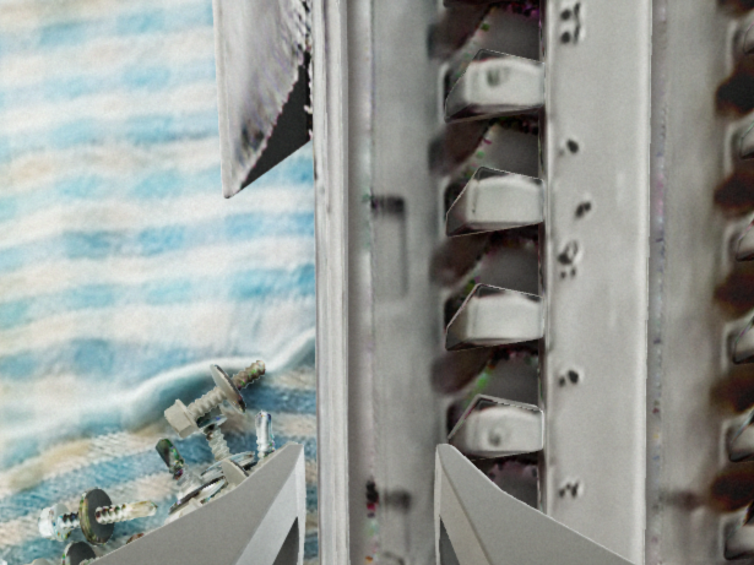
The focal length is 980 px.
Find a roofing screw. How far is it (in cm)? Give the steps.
Location: (52, 522)
Edges: (85, 491), (108, 540)
Size in the image = √((108 - 85)² + (540 - 491)²) = 54 px
Actual size ≈ 1.3 cm
Depth = focal length × actual size / size in the image = 980 × 1.3 / 54 = 23.6 cm
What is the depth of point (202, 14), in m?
0.229
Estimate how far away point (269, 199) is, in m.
0.231
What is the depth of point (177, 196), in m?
0.232
